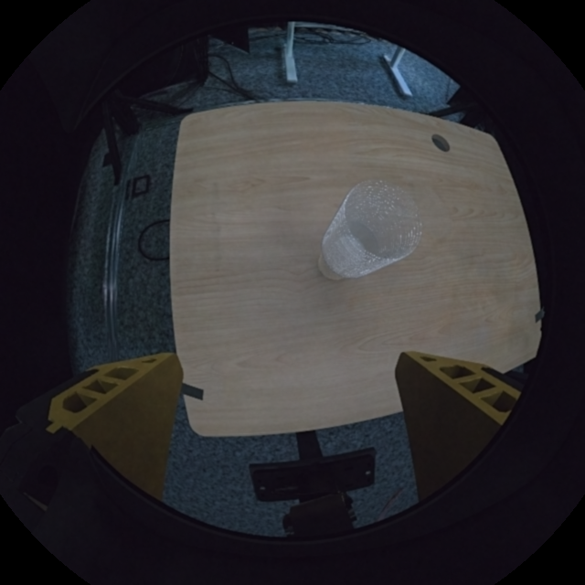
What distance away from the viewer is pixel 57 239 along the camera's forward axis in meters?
0.73

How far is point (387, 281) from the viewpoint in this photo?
364mm

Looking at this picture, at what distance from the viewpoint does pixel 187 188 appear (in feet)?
1.18

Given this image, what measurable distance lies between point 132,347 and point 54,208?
2.475ft

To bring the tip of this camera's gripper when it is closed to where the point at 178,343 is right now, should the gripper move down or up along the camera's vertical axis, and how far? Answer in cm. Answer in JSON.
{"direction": "down", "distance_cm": 4.7}

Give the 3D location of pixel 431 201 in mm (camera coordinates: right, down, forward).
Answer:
(258, -169, 382)

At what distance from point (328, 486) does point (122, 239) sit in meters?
1.20

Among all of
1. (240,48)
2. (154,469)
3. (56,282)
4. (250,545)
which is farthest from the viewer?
(240,48)

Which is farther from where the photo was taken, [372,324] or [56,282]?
[56,282]

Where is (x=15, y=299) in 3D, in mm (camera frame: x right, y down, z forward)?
(-1045, 26, 489)

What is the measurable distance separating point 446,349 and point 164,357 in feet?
1.41

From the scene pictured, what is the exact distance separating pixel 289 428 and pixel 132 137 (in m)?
1.55

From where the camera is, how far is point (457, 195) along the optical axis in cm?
38.8

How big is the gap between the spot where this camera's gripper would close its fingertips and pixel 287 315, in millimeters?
256

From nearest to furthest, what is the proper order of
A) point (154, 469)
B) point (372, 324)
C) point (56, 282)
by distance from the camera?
point (154, 469) → point (372, 324) → point (56, 282)

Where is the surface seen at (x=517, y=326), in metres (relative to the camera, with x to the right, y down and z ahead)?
(0.497, 0.076, 0.375)

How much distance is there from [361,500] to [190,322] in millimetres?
1261

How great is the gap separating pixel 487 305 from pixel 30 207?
1.51 metres

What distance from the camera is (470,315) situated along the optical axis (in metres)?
0.37

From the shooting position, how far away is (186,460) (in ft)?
2.87

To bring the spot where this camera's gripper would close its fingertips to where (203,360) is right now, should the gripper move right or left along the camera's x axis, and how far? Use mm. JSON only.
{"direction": "left", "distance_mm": 131}

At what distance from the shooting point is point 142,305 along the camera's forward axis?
0.92m

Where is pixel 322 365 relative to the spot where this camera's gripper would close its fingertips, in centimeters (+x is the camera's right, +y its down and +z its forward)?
(4.6, 7.7, 25.2)

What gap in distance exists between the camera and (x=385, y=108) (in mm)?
397

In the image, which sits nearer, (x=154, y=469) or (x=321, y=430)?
(x=154, y=469)

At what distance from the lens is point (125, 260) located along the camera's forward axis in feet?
3.05
